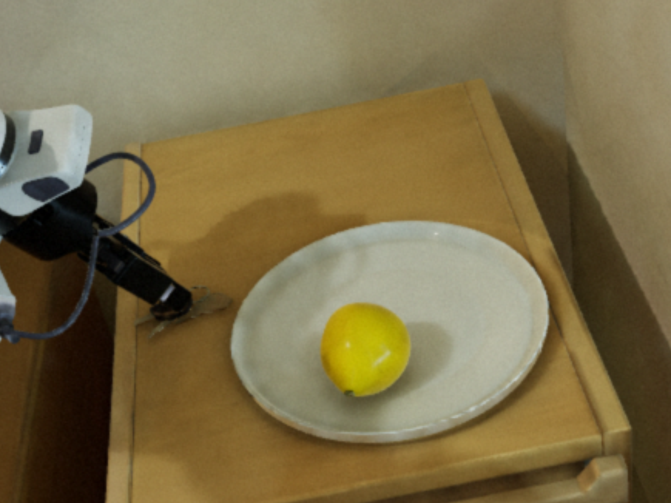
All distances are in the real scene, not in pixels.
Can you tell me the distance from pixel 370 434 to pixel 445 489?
75 millimetres

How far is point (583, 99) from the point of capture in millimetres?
1261

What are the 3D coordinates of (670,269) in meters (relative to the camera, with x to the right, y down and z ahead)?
(0.297, 0.016, 1.039)

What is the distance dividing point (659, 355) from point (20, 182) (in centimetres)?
62.6

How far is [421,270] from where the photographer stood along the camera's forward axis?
1.050m

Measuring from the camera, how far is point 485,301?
1.003 m

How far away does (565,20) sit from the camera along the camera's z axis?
1281mm

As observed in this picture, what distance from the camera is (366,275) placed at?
1058mm

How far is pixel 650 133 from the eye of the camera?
1025 mm

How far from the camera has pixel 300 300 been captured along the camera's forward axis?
104.3cm

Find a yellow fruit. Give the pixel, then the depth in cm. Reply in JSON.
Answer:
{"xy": [364, 367], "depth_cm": 89.5}

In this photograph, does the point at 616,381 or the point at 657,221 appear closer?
the point at 657,221

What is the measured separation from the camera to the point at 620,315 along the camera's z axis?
1272mm

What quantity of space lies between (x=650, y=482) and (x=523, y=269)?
0.401 m

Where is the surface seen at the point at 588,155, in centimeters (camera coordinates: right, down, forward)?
(27.7, -10.6, 128.8)

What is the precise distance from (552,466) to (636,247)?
326 millimetres

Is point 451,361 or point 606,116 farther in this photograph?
point 606,116

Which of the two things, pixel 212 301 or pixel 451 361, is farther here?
pixel 212 301
